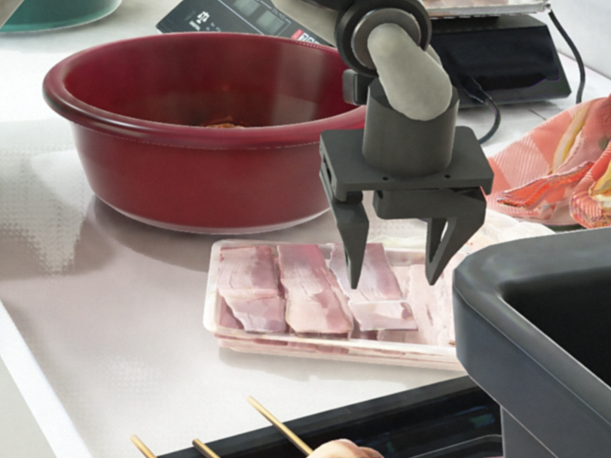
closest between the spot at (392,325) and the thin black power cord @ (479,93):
spot at (392,325)
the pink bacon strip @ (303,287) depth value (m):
1.20
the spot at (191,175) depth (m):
1.31
